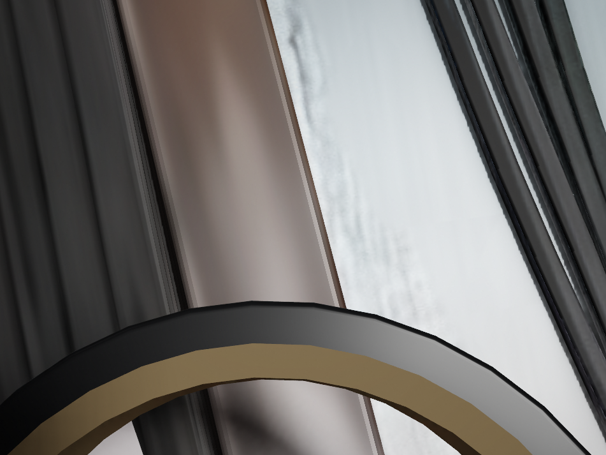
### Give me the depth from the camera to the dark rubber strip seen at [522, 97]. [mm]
293 mm

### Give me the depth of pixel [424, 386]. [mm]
98 mm

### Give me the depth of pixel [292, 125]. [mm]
207 mm

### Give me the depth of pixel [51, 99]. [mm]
179 mm

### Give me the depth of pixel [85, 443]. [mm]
107 mm

